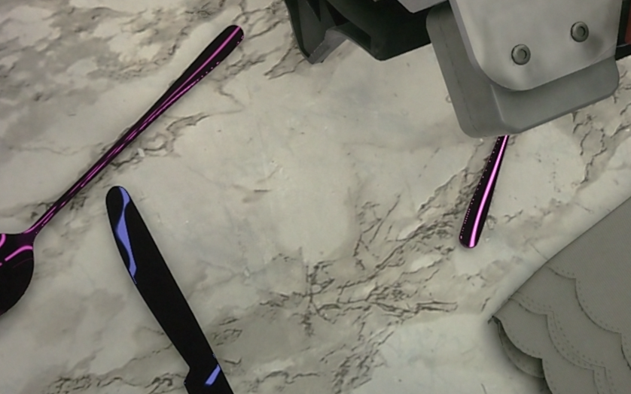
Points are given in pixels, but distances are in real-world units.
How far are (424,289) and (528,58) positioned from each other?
24.5 centimetres

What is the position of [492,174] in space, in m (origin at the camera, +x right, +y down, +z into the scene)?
(0.095, -0.012, 0.516)

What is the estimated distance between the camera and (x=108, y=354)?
45.0 centimetres

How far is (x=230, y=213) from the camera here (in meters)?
0.484

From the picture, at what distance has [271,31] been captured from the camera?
522mm

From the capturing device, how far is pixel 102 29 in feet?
1.652

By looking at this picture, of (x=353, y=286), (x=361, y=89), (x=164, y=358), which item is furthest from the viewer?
(x=361, y=89)

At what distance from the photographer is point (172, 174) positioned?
0.485 metres

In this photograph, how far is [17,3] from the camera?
1.637ft

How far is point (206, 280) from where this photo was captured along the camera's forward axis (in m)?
0.471

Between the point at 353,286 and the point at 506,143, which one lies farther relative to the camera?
the point at 506,143

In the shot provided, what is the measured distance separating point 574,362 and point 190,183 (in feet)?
0.693

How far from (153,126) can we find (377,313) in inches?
5.79

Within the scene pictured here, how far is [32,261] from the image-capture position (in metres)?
0.453

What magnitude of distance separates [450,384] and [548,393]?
0.050 meters

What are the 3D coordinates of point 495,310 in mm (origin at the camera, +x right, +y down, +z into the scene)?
(92, 58, 495)

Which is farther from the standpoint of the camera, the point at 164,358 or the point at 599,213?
the point at 599,213
